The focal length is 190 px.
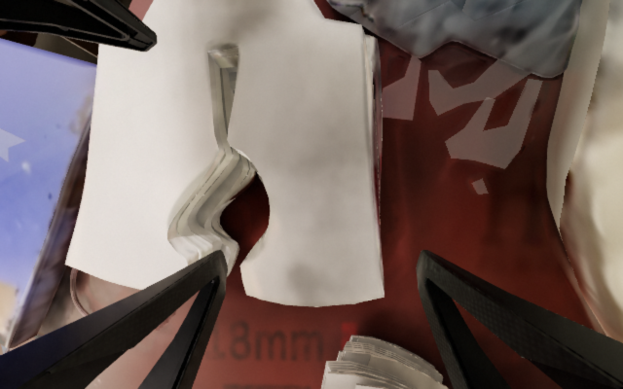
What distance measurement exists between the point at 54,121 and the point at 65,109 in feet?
0.048

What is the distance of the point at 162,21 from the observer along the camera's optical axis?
5.25 inches

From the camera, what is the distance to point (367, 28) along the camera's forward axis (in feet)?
0.569

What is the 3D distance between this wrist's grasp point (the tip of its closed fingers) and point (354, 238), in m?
0.045

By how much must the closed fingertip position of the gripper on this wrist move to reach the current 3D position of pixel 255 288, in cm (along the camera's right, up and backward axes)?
(-4.4, -3.4, -4.2)

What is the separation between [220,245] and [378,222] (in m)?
0.129

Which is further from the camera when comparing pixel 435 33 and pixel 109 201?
pixel 435 33

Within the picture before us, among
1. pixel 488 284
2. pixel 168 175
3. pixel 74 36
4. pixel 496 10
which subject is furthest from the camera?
pixel 496 10

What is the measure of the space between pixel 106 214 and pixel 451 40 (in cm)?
32.0

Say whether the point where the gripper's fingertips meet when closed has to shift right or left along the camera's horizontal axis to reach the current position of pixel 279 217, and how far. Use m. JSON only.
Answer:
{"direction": "left", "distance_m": 0.026}

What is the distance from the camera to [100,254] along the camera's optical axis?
14.1 cm

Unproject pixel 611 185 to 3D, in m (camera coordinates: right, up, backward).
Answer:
(0.180, 0.006, -0.114)

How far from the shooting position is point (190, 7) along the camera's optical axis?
132 millimetres

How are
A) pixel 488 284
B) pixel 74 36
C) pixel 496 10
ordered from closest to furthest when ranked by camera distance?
pixel 488 284 < pixel 74 36 < pixel 496 10

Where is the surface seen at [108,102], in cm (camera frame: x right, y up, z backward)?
(-14.6, 6.6, -13.7)

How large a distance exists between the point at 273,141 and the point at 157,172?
0.285 ft

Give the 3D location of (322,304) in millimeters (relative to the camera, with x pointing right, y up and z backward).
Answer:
(8, -78, -134)

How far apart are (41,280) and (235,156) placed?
226 mm

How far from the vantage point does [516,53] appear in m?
0.168

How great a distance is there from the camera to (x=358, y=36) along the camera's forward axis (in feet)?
0.416

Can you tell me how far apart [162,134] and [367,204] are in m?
0.153

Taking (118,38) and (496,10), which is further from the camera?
(496,10)

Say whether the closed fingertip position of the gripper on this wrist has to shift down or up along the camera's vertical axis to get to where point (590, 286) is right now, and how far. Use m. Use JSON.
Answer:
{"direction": "down", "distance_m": 0.029}

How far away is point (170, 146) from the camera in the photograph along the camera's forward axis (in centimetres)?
13.6

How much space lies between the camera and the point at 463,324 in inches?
2.91

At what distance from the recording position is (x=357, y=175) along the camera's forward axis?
130 millimetres

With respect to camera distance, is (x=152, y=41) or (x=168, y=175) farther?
(x=168, y=175)
